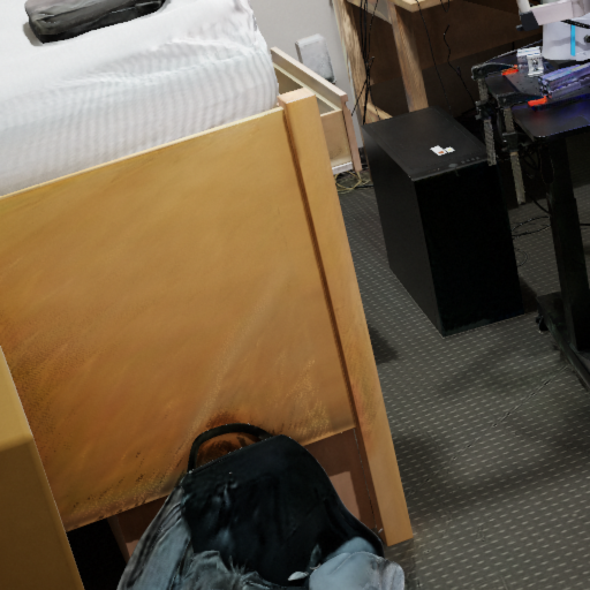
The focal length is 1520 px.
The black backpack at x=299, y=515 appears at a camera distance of 3.09 m.
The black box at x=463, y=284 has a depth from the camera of 4.05 m.
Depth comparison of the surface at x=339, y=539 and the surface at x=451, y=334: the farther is the surface at x=451, y=334.
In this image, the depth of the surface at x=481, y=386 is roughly 3.81 m.
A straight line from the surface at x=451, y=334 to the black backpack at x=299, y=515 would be 1.14 m long.
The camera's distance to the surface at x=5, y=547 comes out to 2.20 m.
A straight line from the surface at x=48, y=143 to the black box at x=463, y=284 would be 1.52 m long.
